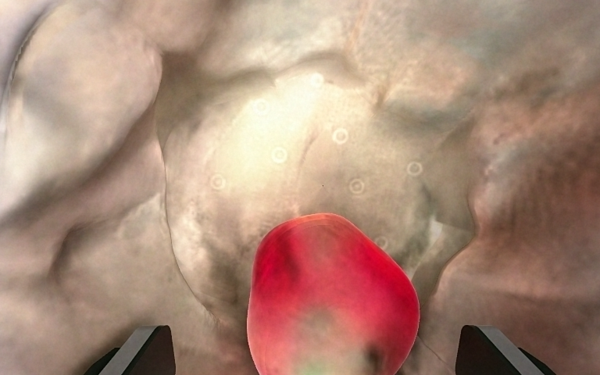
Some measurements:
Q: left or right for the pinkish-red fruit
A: right
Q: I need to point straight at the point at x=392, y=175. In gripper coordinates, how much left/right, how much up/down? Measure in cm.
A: 5.0 right, 3.8 up
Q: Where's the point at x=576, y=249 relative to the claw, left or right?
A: right
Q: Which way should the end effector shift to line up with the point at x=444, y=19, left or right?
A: right
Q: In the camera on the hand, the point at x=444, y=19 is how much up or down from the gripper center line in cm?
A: 10.6 up
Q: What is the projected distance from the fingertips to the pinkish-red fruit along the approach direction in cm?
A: 1.3
